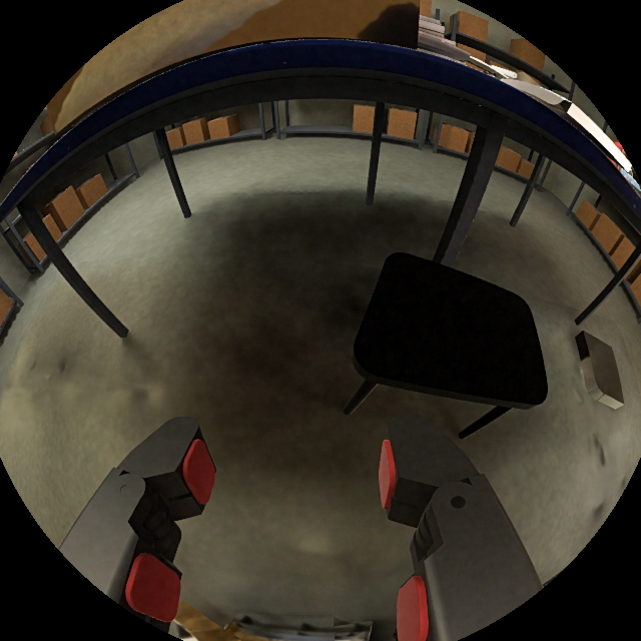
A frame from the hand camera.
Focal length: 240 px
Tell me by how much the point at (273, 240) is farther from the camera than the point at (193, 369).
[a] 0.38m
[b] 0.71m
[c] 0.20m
a
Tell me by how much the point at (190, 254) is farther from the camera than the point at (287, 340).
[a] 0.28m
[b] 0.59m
a
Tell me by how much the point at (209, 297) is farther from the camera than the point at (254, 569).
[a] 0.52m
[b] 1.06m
a
